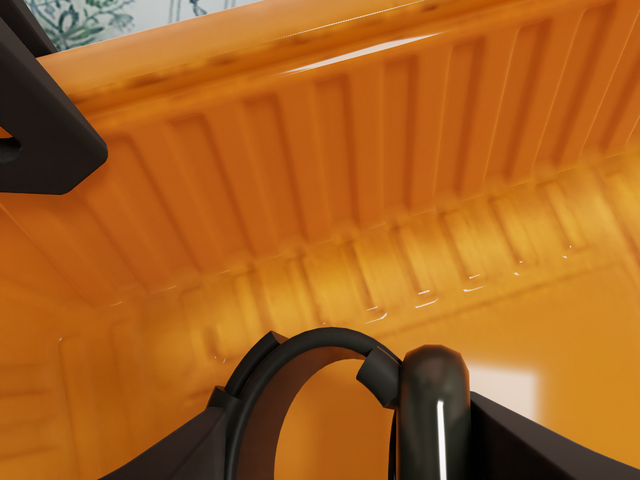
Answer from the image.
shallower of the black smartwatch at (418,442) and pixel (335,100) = the black smartwatch at (418,442)
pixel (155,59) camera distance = 10.6 centimeters
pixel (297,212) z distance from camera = 14.9 centimeters
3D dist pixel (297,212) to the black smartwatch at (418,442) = 8.0 centimeters
